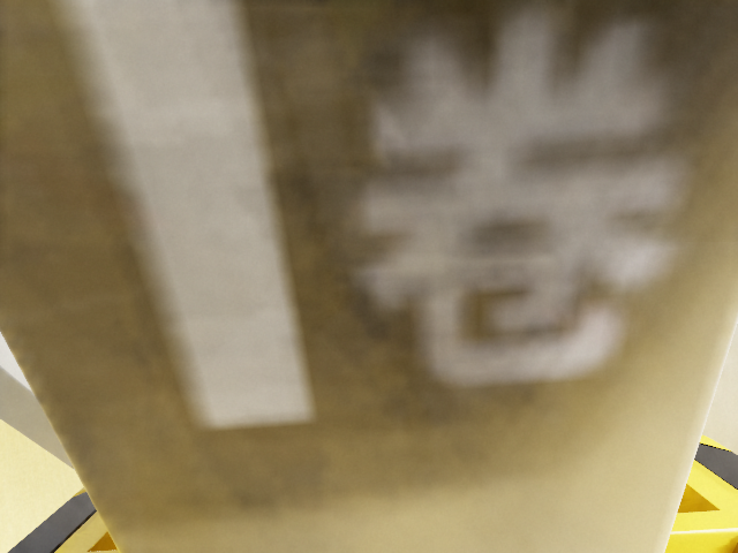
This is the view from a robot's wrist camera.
estimated depth of the spot at (593, 324) (centimeters): 2
real distance the spot at (412, 188) to the spot at (127, 445) (centimeters): 2
estimated depth of the spot at (412, 188) (centimeters): 2
the spot at (593, 324) / the spot at (179, 300) distance (centimeters): 2
depth to the spot at (163, 515) (centimeters): 3
